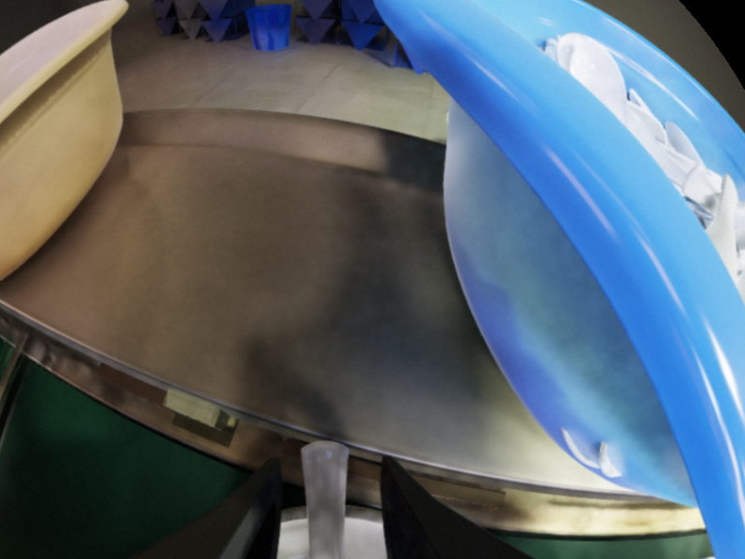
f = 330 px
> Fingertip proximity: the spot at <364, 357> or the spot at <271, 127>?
The spot at <364, 357>
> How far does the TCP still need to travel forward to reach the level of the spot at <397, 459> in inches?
About 0.6 inches
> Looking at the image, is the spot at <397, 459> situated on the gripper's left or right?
Right
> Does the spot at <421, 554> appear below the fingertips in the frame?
Yes
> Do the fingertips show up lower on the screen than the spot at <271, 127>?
Yes
